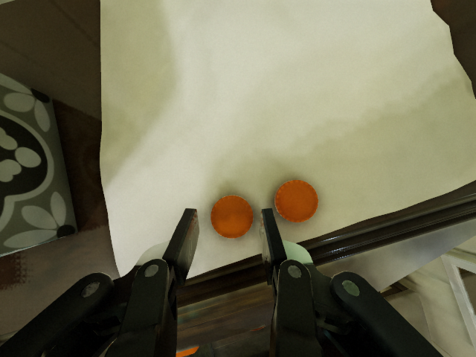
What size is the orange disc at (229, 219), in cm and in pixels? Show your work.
Physical size ≈ 3.2 cm
Opposite edges: (217, 232), (247, 201)
Size in pixels = √((247 - 217)² + (232 - 201)²) = 43 px
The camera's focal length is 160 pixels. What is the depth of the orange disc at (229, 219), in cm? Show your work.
Depth = focal length × physical size / size in pixels = 160 × 3.2 / 43 = 11.9 cm
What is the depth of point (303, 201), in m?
0.12
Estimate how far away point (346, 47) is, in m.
0.13
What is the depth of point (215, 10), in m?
0.13
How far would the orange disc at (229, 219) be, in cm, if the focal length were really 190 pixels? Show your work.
Depth = focal length × physical size / size in pixels = 190 × 3.2 / 43 = 14.1 cm
